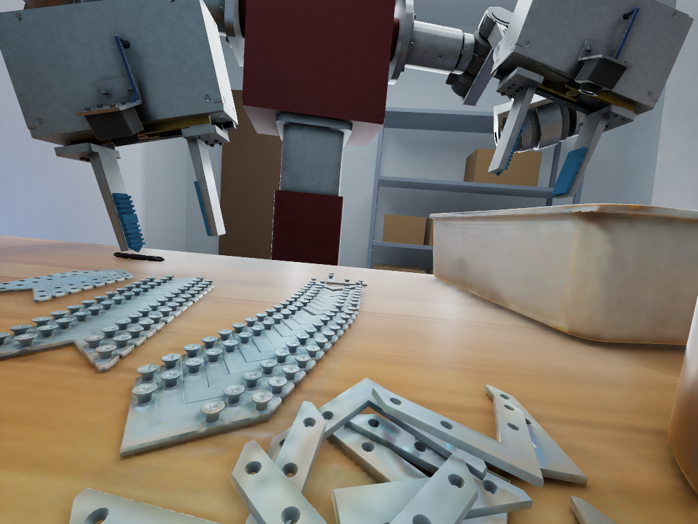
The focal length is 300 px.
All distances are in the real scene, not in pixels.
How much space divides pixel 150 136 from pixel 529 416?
0.310 m

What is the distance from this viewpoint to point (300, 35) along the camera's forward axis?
21.19 inches

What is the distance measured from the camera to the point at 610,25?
0.270 m

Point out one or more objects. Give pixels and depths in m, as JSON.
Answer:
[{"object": "bracket", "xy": [273, 501], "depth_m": 0.058}]

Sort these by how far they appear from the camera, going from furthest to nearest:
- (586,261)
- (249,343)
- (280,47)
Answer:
1. (280,47)
2. (586,261)
3. (249,343)

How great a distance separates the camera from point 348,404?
0.296 feet

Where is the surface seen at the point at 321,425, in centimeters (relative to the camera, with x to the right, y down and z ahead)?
(-0.7, 4.3, 7.9)

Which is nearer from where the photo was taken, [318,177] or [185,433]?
[185,433]

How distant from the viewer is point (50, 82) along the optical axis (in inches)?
8.70

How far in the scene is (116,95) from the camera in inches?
8.85

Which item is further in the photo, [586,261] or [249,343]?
[586,261]

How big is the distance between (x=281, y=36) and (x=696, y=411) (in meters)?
0.665

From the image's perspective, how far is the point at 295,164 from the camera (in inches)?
23.20

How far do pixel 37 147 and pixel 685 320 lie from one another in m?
1.120

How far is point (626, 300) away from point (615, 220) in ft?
0.160

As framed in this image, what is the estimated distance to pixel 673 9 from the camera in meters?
0.269

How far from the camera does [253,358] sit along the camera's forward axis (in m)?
0.125

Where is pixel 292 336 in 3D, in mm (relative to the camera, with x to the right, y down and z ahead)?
(-29, 38, 152)
